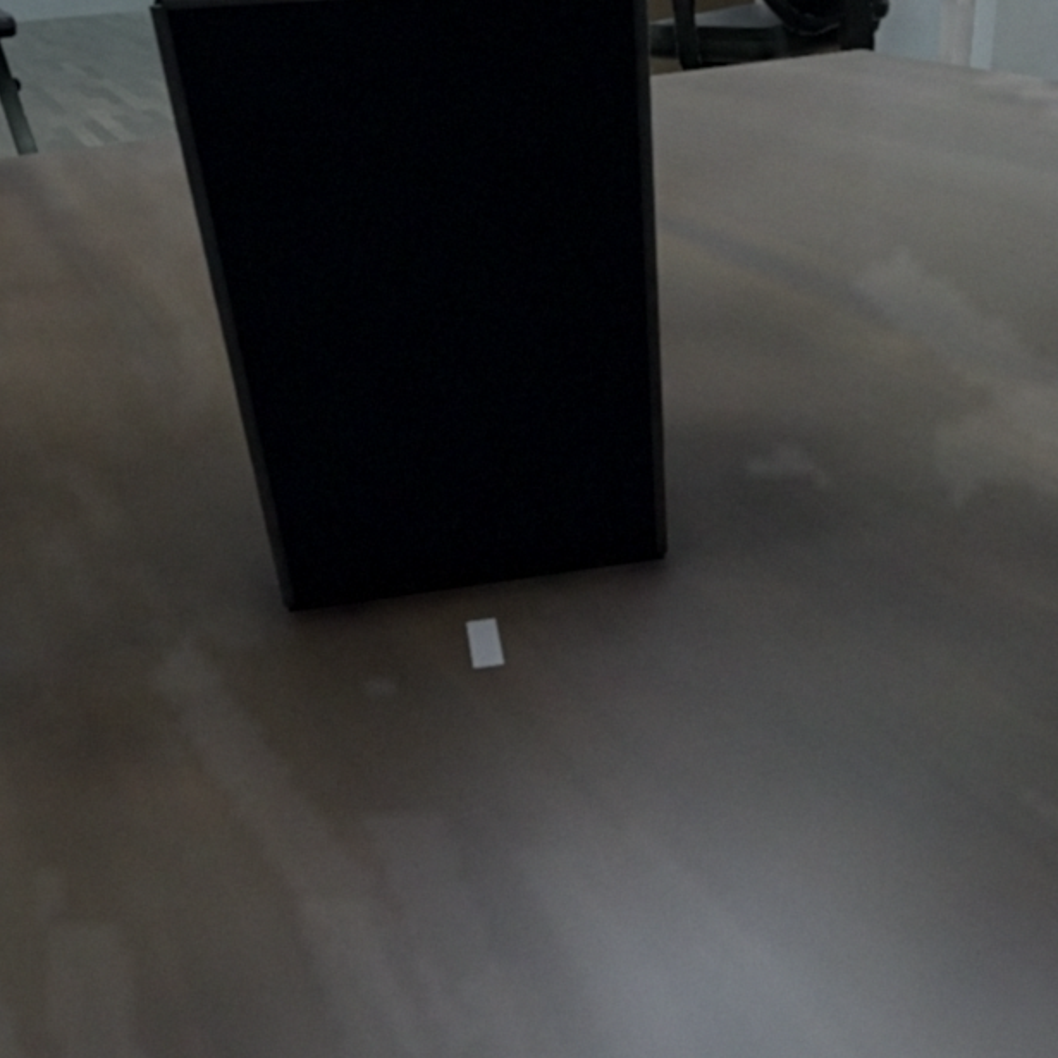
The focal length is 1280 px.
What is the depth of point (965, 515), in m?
0.31
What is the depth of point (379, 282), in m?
0.25
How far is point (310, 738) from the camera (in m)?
0.24
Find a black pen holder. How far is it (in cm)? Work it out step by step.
Location: (379, 344)
Opposite edges: (211, 291), (657, 227)
Size in the image = √((657 - 211)² + (291 - 227)²) = 451 px
Actual size ≈ 8.6 cm
Distance from the camera = focal length · actual size / size in the image = 1280 · 8.6 / 451 = 24.4 cm
